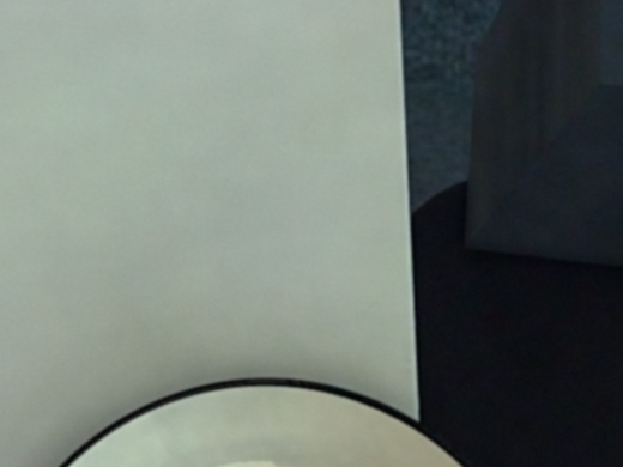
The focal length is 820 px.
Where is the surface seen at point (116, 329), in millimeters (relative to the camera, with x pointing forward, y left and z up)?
(301, 73, -36)

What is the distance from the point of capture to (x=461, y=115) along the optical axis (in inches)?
45.88

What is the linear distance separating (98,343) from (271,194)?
0.286 feet

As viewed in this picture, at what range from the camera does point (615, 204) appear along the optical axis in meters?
0.435

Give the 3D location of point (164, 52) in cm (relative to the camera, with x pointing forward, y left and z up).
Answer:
(33.7, 6.1, 7.4)

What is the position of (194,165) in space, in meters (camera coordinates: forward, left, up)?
(0.322, 0.046, 0.027)

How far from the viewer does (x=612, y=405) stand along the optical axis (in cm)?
50.8

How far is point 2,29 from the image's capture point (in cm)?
33.6

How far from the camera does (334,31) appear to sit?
343 millimetres

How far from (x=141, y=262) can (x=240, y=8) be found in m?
0.116

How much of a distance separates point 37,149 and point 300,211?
0.352 ft

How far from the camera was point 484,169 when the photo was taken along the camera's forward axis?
0.503 m

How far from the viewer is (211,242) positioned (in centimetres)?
31.3

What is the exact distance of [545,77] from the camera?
15.58 inches

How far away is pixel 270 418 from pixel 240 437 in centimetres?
1.3

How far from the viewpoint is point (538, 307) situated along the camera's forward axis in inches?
20.64
